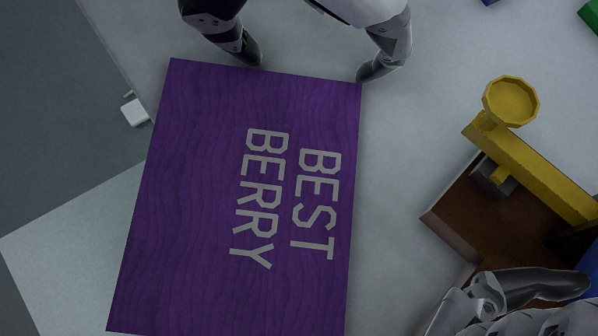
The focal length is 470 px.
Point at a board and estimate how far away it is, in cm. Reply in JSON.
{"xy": [207, 190], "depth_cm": 24.5}
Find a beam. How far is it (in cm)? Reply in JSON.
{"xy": [573, 205], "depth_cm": 21.5}
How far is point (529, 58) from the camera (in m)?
0.30
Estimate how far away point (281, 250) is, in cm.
23.8
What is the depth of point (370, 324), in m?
0.24
